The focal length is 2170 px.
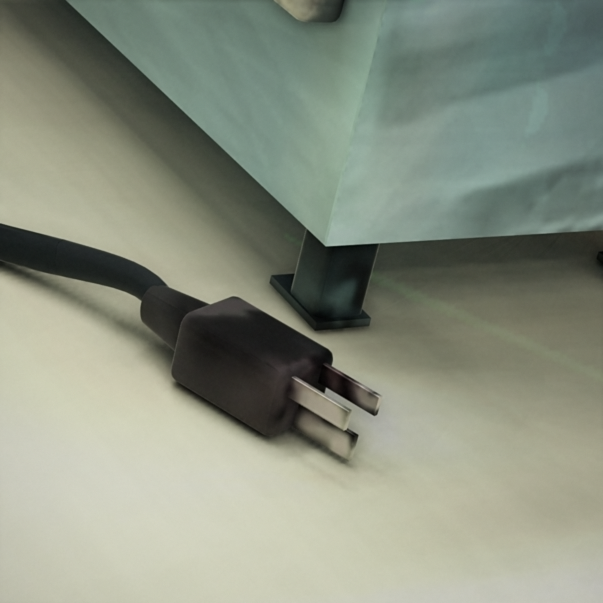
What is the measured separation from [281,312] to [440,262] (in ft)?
0.233

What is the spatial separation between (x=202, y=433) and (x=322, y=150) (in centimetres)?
8.4

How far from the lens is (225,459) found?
1.718 feet

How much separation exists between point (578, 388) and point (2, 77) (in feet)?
0.729

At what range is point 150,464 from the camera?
1.686 feet

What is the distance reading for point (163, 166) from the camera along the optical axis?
2.183 ft

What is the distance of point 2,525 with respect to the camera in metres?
0.478

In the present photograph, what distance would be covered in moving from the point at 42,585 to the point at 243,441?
0.086 metres

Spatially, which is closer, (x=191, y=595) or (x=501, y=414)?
(x=191, y=595)

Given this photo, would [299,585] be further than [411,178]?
No

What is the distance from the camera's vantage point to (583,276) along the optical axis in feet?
2.172

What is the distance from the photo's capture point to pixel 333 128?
55.9 cm

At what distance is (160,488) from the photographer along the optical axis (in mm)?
506

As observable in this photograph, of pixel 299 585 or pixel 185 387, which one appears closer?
pixel 299 585

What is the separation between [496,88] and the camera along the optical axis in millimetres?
569

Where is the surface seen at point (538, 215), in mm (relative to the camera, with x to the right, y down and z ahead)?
(66, -24, 601)

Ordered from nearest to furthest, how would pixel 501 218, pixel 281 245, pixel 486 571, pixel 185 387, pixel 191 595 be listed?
pixel 191 595 → pixel 486 571 → pixel 185 387 → pixel 501 218 → pixel 281 245

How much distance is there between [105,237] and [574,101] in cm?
13.7

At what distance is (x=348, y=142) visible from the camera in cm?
55.4

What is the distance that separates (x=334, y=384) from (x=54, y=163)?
15.2 centimetres

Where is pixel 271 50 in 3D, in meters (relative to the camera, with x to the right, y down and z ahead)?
(-0.008, -0.067, 0.582)

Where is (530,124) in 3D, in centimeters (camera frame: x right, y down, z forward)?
(6.1, -4.7, 58.1)

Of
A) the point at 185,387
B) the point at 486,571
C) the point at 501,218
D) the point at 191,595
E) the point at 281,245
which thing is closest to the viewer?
the point at 191,595
